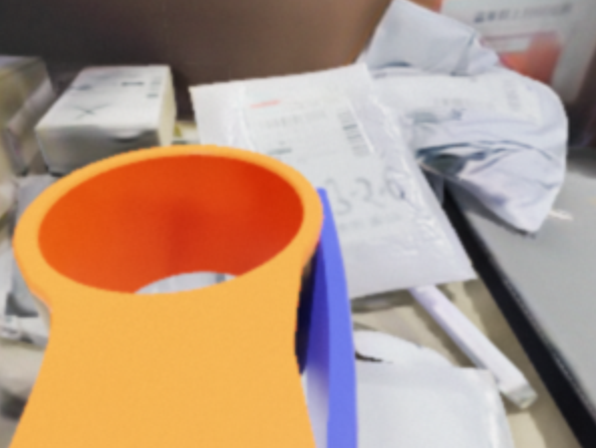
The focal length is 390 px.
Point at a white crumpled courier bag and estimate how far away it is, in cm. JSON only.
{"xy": [420, 63], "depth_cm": 34.0}
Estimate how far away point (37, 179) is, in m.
0.271
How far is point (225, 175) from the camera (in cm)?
14.2
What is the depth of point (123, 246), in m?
0.146
